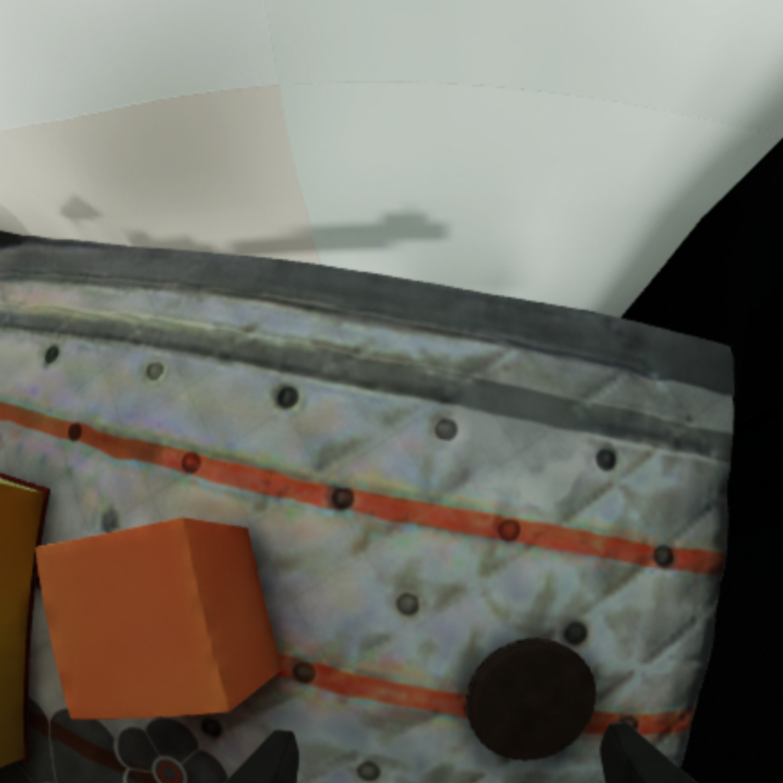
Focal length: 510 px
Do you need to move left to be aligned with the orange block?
yep
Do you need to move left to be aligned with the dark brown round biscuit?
nope
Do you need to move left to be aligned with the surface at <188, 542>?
yep
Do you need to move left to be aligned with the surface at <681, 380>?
nope
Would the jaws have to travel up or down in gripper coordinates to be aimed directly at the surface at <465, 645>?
down
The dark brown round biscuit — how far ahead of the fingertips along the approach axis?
5.3 centimetres
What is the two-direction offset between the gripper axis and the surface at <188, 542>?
7.1 centimetres to the left; 2.6 centimetres up
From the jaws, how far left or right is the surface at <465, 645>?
1.0 centimetres to the right
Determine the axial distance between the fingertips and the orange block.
3.7 centimetres
